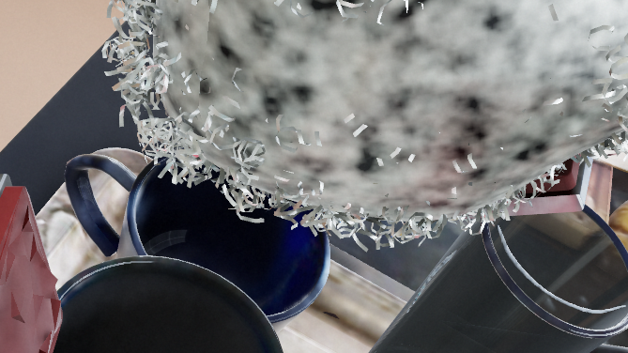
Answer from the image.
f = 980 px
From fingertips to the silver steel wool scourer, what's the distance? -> Close to 1.4 centimetres.
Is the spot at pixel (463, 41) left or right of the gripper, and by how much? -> It comes to 0.5 centimetres right.
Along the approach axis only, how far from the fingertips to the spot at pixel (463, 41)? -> 1.0 centimetres along the approach axis.
